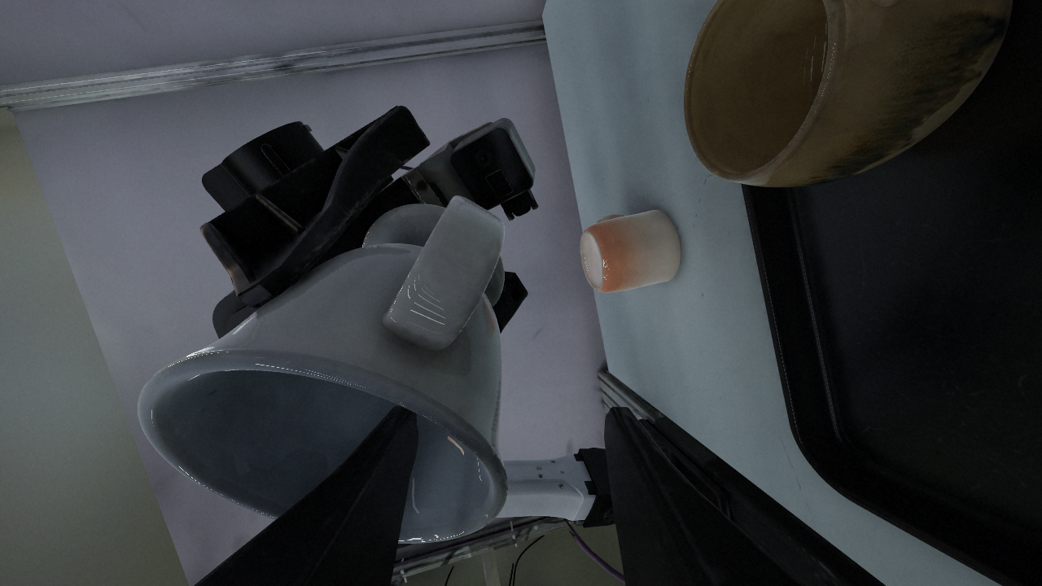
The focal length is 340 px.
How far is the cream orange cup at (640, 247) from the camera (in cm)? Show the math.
Physical size ≈ 11.8 cm
Endpoints: (580, 258), (680, 241)
Size in pixels = √((680 − 580)² + (258 − 241)²) = 101 px
Distance from the camera = focal length × physical size / size in pixels = 340 × 11.8 / 101 = 39.7 cm
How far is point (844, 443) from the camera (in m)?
0.242
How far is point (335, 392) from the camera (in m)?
0.131
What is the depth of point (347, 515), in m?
0.064
